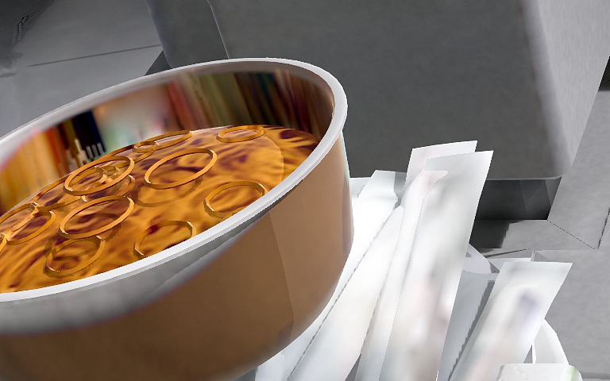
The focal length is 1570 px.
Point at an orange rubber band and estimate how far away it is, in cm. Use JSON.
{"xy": [96, 201], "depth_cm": 42.7}
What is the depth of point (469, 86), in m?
0.75
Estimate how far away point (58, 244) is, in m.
0.42
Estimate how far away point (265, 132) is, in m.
0.46
